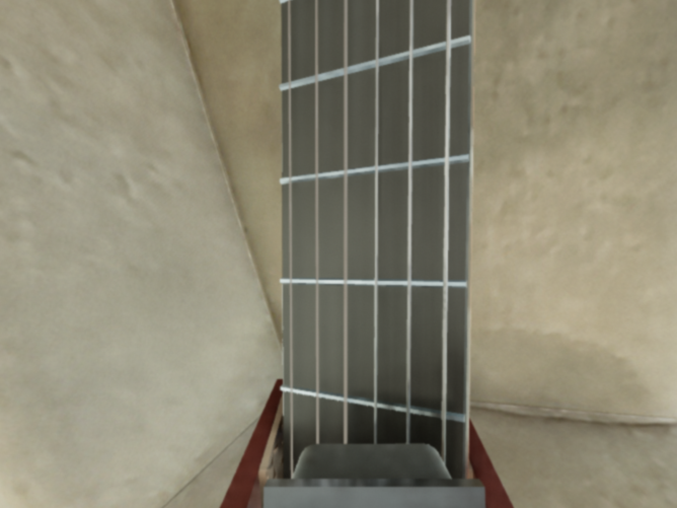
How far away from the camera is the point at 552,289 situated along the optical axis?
437mm

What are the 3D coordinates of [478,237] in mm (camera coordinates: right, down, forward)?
(181, -20, 447)

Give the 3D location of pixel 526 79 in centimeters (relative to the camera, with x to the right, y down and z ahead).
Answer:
(20.0, -18.4, 37.3)

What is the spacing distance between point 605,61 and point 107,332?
2.004ft

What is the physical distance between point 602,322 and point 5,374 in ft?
2.184

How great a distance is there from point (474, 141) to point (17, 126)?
47.6 centimetres

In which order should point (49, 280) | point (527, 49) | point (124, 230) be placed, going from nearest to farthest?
point (527, 49) < point (49, 280) < point (124, 230)

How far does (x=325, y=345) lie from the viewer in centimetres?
10.2

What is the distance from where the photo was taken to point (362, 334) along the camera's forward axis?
97mm

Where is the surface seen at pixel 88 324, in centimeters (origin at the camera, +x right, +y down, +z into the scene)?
(-28.0, 8.1, 41.9)

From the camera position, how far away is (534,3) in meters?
0.350

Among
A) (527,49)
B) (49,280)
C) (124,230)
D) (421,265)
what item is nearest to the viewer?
(421,265)

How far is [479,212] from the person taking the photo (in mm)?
436

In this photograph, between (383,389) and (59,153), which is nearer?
(383,389)

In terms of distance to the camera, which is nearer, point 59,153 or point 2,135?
point 2,135

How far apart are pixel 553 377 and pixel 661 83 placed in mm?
367

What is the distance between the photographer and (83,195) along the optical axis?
16.49 inches

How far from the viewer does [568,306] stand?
43.8cm

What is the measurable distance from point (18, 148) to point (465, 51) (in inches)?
17.87

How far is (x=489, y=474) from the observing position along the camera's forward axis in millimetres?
90

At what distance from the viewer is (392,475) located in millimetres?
48

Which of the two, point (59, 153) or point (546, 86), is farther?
point (59, 153)

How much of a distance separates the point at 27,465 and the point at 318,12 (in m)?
0.516
